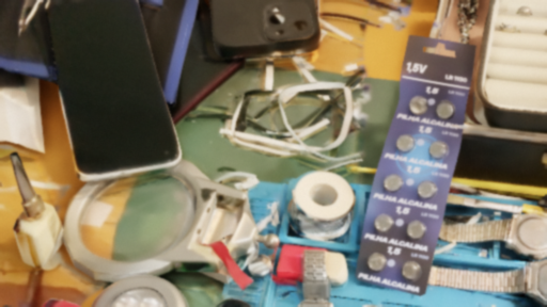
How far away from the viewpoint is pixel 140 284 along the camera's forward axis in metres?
0.905

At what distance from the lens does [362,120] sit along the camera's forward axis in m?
1.023

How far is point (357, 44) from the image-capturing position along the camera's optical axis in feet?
3.538

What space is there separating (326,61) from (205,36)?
0.313 feet

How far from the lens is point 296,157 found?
100.1 cm

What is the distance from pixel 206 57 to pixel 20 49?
140mm

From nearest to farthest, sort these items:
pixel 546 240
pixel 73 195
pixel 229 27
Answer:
pixel 546 240 < pixel 73 195 < pixel 229 27

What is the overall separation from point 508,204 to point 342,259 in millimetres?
123

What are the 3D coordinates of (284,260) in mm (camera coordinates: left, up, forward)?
(-7, -71, 923)

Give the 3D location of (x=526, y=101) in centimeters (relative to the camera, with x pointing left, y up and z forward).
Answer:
(-16.6, 3.4, 91.3)

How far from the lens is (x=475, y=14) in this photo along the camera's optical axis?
1004mm

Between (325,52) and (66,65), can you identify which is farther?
(325,52)

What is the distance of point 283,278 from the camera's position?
3.031 ft

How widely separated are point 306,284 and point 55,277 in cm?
17.1

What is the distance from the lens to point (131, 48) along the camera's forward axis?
1020mm

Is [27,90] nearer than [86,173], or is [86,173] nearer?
[86,173]

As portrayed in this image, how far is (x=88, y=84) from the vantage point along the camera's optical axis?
3.269 ft
